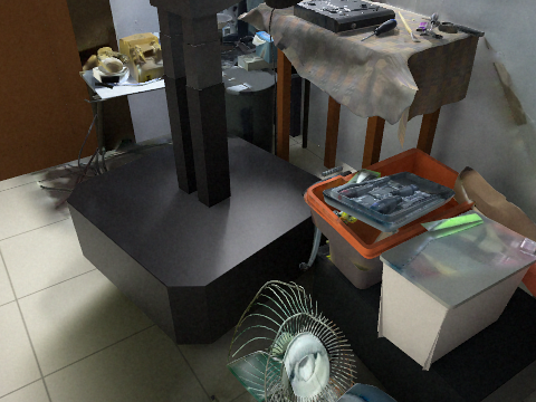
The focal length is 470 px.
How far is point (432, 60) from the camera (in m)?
1.248
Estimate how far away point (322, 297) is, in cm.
131.0
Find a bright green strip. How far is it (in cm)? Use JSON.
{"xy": [442, 223], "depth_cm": 101.1}
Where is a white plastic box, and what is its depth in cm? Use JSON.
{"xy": [442, 300], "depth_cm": 83.1}
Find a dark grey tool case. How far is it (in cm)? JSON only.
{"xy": [383, 202], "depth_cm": 95.0}
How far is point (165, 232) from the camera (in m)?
1.247
